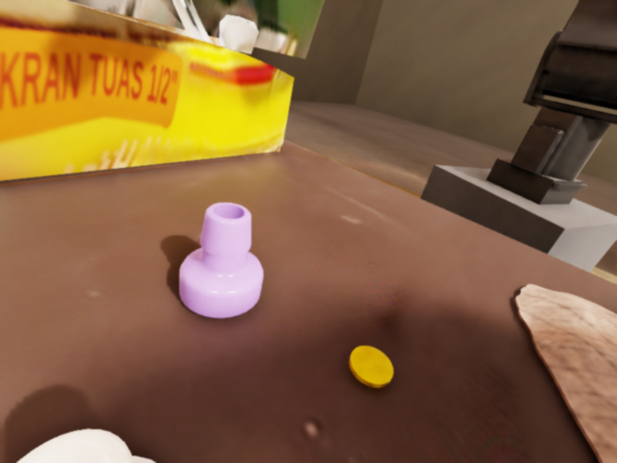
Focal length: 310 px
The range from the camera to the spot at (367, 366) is eight centimetres.
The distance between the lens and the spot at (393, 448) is seven centimetres.
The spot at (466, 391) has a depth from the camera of nine centimetres.
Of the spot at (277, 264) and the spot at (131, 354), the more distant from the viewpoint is the spot at (277, 264).
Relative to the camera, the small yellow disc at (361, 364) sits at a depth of eight centimetres.
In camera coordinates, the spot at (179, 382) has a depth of seven centimetres.
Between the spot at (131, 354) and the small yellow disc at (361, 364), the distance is six centimetres.
